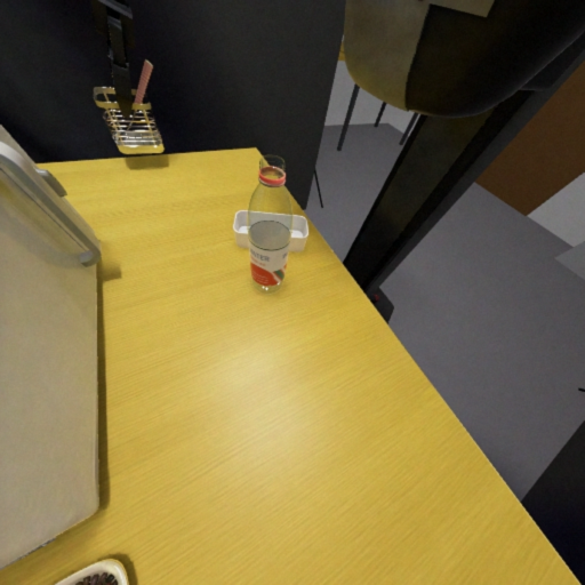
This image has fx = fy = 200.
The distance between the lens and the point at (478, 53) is 0.176 metres.
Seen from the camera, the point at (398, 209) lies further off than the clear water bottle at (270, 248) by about 0.224 metres.
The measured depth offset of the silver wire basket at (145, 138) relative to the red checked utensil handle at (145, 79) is 0.082 metres.
